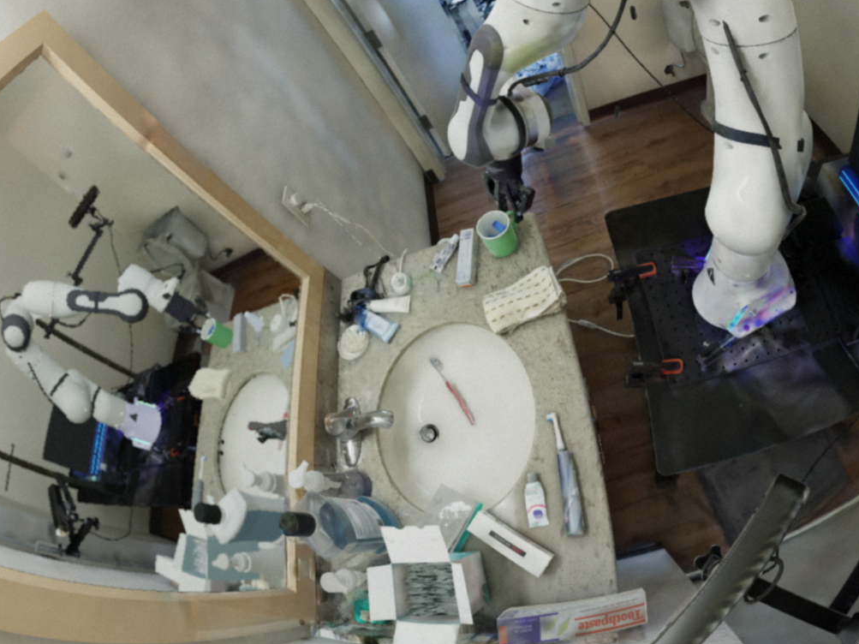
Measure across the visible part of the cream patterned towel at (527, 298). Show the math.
Real span ~ 16.1 cm
Opposite edges: (486, 318), (560, 283)
Span in the image = sqrt((560 - 486)**2 + (318 - 283)**2) = 82 px
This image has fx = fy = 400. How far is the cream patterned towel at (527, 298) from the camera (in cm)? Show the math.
Depth = focal length * real span / span in the image = 400 * 16.1 / 82 = 78.5 cm
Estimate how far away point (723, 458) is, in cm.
50.3
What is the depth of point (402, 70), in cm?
200.8
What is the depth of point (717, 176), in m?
0.350
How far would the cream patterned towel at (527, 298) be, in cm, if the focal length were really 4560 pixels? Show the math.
Depth = focal length * real span / span in the image = 4560 * 16.1 / 82 = 895.3 cm
